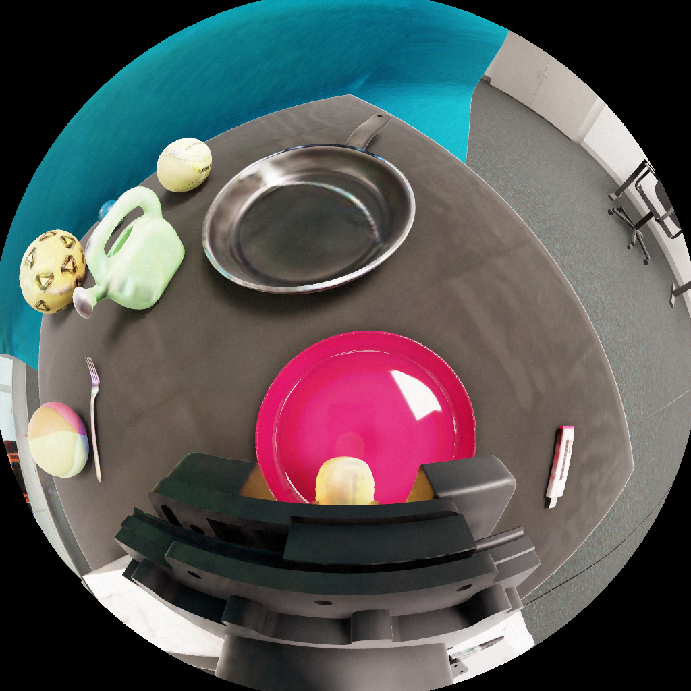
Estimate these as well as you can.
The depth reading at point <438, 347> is 22.2 centimetres.
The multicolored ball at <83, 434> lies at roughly 18.2 centimetres from the camera.
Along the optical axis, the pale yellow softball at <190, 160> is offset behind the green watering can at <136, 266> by 4.4 centimetres.
